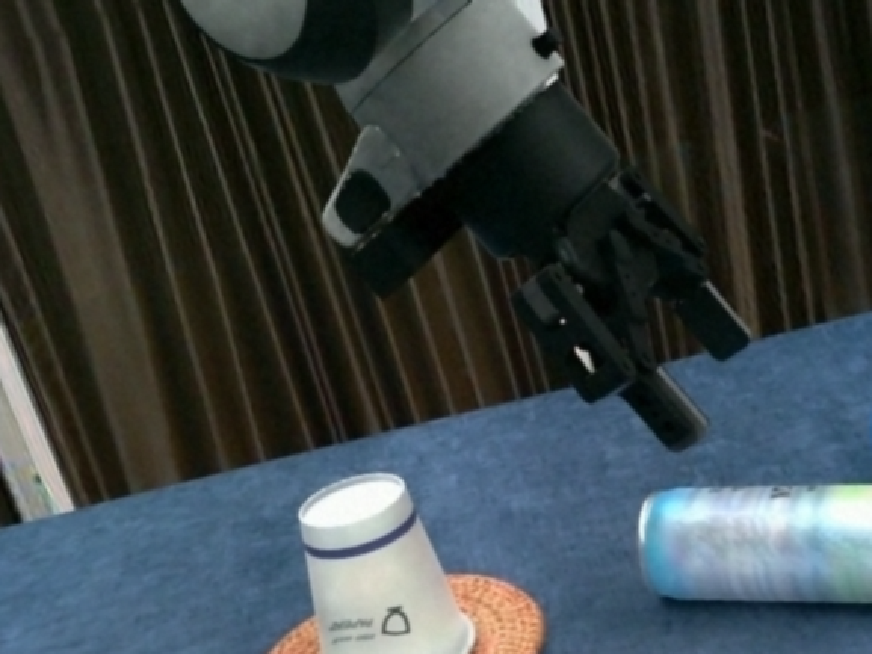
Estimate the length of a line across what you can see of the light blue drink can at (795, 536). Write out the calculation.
Actual size ≈ 5.5 cm
Opposite edges: (795, 486), (795, 600)
Size in the image = 600 − 486 = 114 px
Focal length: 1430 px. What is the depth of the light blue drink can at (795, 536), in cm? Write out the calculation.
Distance = focal length × actual size ÷ size in the image = 1430 × 5.5 ÷ 114 = 69.0 cm
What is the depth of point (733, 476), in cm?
85.0
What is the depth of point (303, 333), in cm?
123.7
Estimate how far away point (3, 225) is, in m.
1.197
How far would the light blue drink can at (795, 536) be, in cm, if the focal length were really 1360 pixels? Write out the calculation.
Distance = focal length × actual size ÷ size in the image = 1360 × 5.5 ÷ 114 = 65.6 cm
